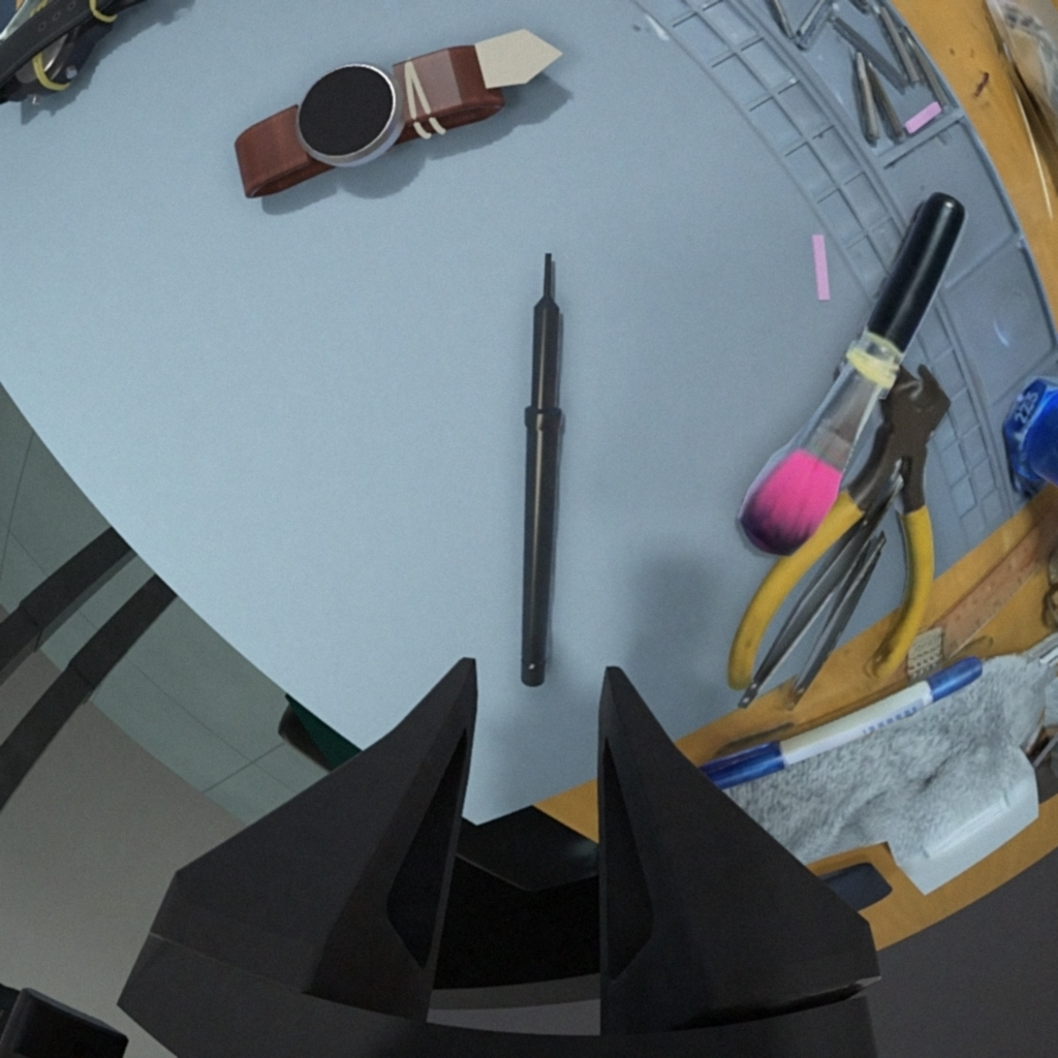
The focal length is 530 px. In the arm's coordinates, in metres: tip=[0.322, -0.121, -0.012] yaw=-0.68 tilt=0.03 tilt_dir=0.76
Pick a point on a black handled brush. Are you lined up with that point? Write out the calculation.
Black handled brush: at (774, 500)
Spot straight below the gripper: (547, 560)
Error right in the image ~ 0.059 m
Error up in the image ~ 0.029 m
Image right, in the arm's axes = (cos(yaw), sin(yaw)) = (cos(-0.68), sin(-0.68)) = (0.778, -0.629)
Image up, in the arm's axes = (-sin(yaw), cos(yaw)) = (0.629, 0.778)
Move = error right * image right + error up * image up = 0.059 * (0.778, -0.629) + 0.029 * (0.629, 0.778) = (0.064, -0.015) m
Target = tip + move = (0.322, -0.121) + (0.064, -0.015) = (0.386, -0.136) m
Distance to move = sqrt(0.064**2 + (-0.015)**2) = 0.066 m
Lined up (within 0.02 m)? 0.066 >= 0.02, so no
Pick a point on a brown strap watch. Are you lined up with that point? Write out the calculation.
Brown strap watch: at (306, 138)
Spot straight below the gripper: (547, 560)
Error right in the image ~ -0.062 m
Error up in the image ~ 0.117 m
Image right, in the arm's axes = (cos(yaw), sin(yaw)) = (cos(-0.68), sin(-0.68)) = (0.778, -0.629)
Image up, in the arm's axes = (-sin(yaw), cos(yaw)) = (0.629, 0.778)
Move = error right * image right + error up * image up = -0.062 * (0.778, -0.629) + 0.117 * (0.629, 0.778) = (0.025, 0.130) m
Target = tip + move = (0.322, -0.121) + (0.025, 0.130) = (0.347, 0.009) m
Distance to move = sqrt(0.025**2 + 0.130**2) = 0.132 m
Lined up (within 0.02 m)? 0.132 >= 0.02, so no
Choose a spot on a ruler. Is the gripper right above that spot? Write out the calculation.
Ruler: at (996, 581)
Spot straight below the gripper: (547, 560)
Error right in the image ~ 0.188 m
Error up in the image ~ -0.007 m
Image right, in the arm's axes = (cos(yaw), sin(yaw)) = (cos(-0.68), sin(-0.68)) = (0.778, -0.629)
Image up, in the arm's axes = (-sin(yaw), cos(yaw)) = (0.629, 0.778)
Move = error right * image right + error up * image up = 0.188 * (0.778, -0.629) + (-0.007) * (0.629, 0.778) = (0.142, -0.124) m
Target = tip + move = (0.322, -0.121) + (0.142, -0.124) = (0.464, -0.245) m
Distance to move = sqrt(0.142**2 + (-0.124)**2) = 0.189 m
Lined up (within 0.02 m)? 0.189 >= 0.02, so no
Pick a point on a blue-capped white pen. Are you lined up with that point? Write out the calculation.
Blue-capped white pen: at (736, 770)
Spot straight below the gripper: (547, 560)
Error right in the image ~ 0.085 m
Error up in the image ~ -0.099 m
Image right, in the arm's axes = (cos(yaw), sin(yaw)) = (cos(-0.68), sin(-0.68)) = (0.778, -0.629)
Image up, in the arm's axes = (-sin(yaw), cos(yaw)) = (0.629, 0.778)
Move = error right * image right + error up * image up = 0.085 * (0.778, -0.629) + (-0.099) * (0.629, 0.778) = (0.004, -0.130) m
Target = tip + move = (0.322, -0.121) + (0.004, -0.130) = (0.326, -0.251) m
Distance to move = sqrt(0.004**2 + (-0.130)**2) = 0.130 m
Lined up (within 0.02 m)? 0.130 >= 0.02, so no
